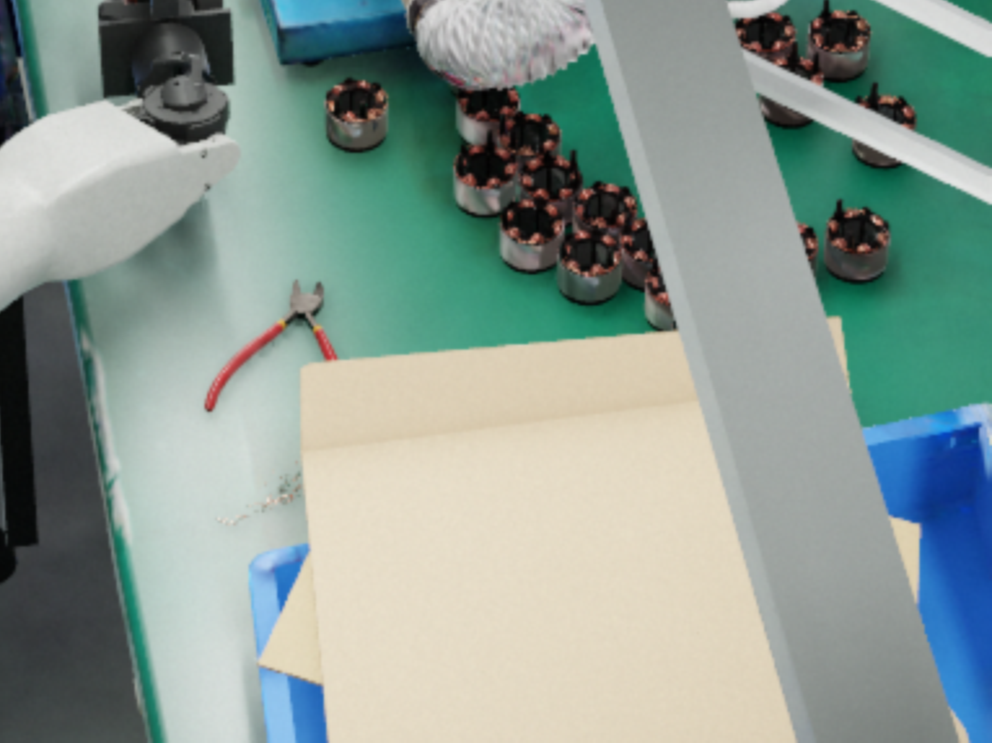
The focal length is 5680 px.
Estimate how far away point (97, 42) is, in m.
4.524
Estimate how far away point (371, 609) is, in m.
3.944
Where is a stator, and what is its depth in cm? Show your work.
Pixel: (581, 286)
Edge pixels: (589, 230), (589, 305)
Apparent size = 305 − 230 = 75 px
True size ≈ 5.8 cm
Depth = focal length × true size ÷ apparent size = 5680 × 5.8 ÷ 75 = 439.3 cm
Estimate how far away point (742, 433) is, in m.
2.543
